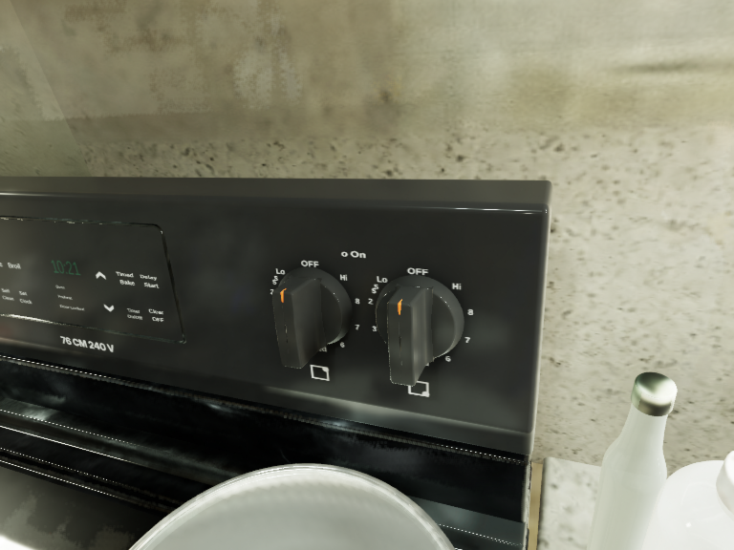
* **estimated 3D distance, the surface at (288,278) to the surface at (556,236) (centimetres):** 20.8
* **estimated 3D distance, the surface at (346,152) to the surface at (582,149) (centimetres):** 17.6
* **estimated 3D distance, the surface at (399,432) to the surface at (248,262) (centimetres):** 17.7
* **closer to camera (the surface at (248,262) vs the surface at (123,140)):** surface at (248,262)
